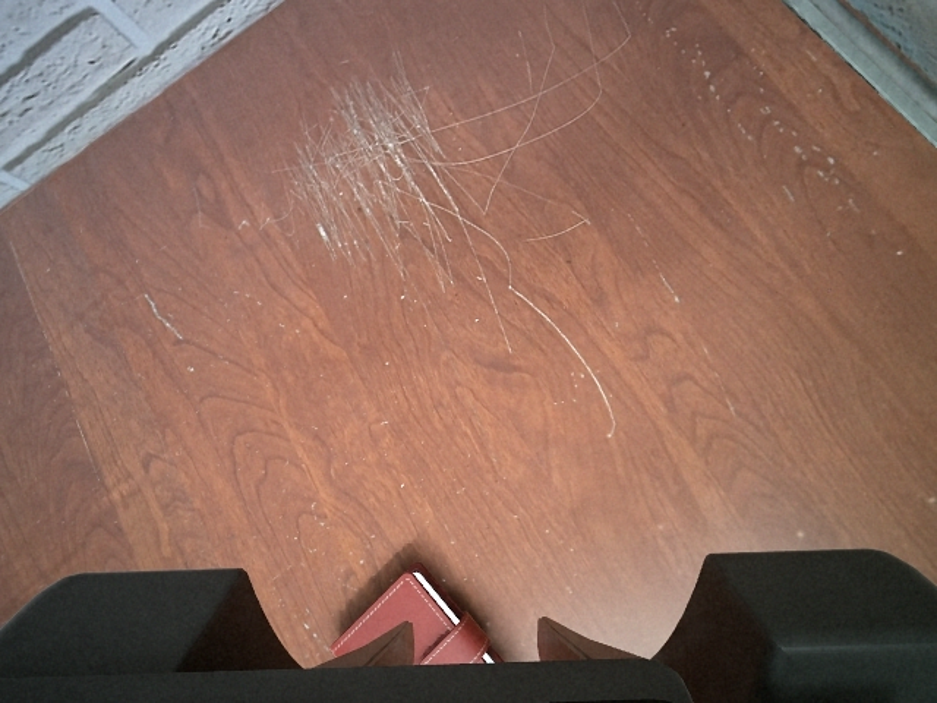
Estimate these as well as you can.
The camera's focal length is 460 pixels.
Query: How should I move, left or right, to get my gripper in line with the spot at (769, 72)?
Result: Right!
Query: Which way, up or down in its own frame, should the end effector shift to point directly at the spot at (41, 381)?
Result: Move the gripper down.
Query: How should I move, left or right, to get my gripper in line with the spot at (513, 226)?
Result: Right!
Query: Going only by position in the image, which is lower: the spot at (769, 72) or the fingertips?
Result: In the image, the fingertips appear lower than the spot at (769, 72).
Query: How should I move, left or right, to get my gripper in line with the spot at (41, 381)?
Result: Left!
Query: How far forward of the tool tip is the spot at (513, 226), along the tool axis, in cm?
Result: 21.9 cm in the pointing direction.
